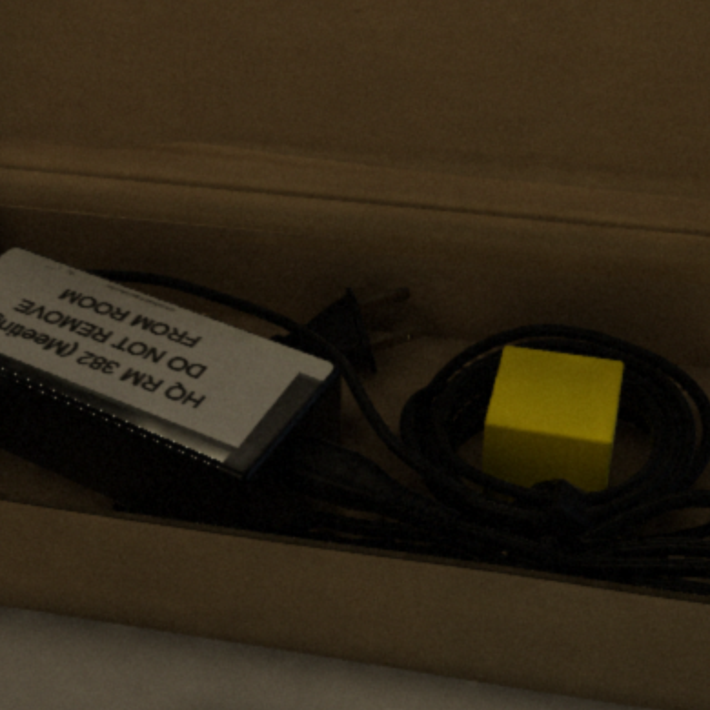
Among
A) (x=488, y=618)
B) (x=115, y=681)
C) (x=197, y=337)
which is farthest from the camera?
(x=197, y=337)

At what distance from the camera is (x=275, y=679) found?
0.971ft

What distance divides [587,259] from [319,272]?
3.00 inches

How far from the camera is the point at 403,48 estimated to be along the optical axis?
35.9 centimetres

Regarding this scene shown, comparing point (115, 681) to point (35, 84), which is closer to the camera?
point (115, 681)

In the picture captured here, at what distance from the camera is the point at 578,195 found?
13.97 inches

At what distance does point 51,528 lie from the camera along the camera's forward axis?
286 mm

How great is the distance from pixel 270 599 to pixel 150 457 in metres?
0.047

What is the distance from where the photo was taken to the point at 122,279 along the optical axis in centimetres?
37.2

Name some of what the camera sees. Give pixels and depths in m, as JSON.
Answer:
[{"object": "black power adapter cable", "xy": [368, 412], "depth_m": 0.315}]

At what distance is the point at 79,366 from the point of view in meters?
0.323

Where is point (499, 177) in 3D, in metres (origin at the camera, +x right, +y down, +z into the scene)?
(0.040, -0.049, 0.358)

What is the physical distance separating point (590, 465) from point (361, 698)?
3.04 inches

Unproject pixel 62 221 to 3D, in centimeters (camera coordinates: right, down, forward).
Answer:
(-8.7, -4.0, 38.3)

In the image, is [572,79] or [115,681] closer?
[115,681]

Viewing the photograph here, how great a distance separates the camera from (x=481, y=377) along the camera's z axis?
13.64 inches

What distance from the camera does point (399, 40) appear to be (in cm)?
35.9

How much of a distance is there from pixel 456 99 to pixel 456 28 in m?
0.019
